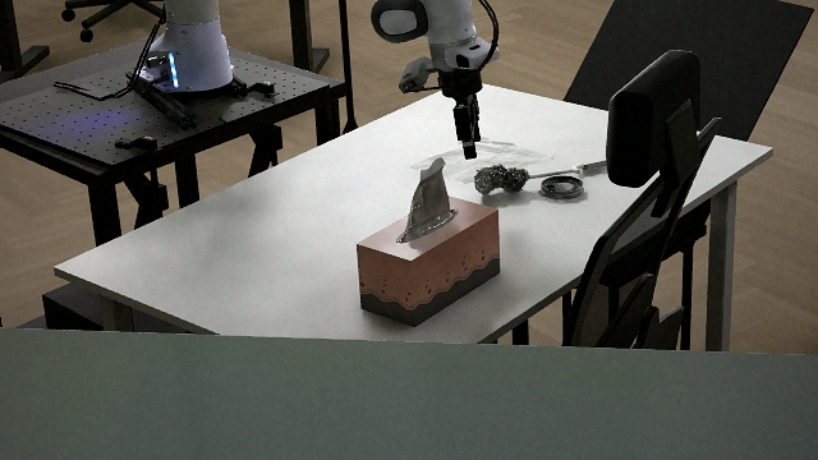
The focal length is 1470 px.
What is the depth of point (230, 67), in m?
3.17
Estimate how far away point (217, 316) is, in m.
2.45
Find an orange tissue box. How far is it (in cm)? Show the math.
Pixel: (446, 268)
Endpoints: (360, 299), (498, 223)
Size in pixels = sqrt((498 - 360)**2 + (299 - 223)**2) = 158 px
True size ~ 27.0 cm
Distance = focal length * true size / size in pixels = 1470 * 27.0 / 158 = 251.2 cm
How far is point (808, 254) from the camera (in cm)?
413.5
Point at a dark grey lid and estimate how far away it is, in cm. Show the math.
Pixel: (563, 191)
Endpoints: (540, 187), (584, 187)
Size in pixels = 584 - 540 = 44 px
True size ~ 8.8 cm
Distance = focal length * true size / size in pixels = 1470 * 8.8 / 44 = 294.0 cm
